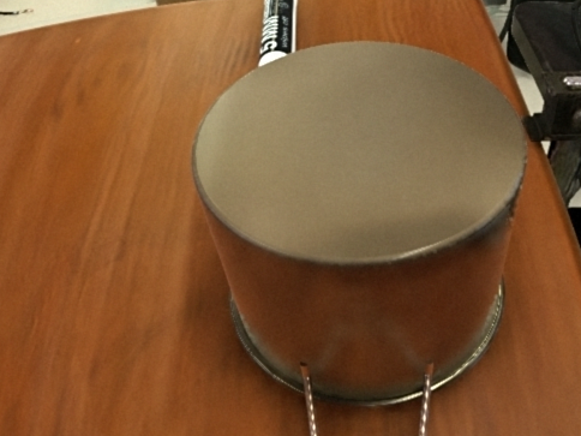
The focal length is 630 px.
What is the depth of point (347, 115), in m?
0.167
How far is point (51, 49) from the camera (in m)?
0.328
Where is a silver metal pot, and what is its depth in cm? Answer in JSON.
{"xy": [361, 222], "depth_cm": 14.2}
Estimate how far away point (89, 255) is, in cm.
22.7
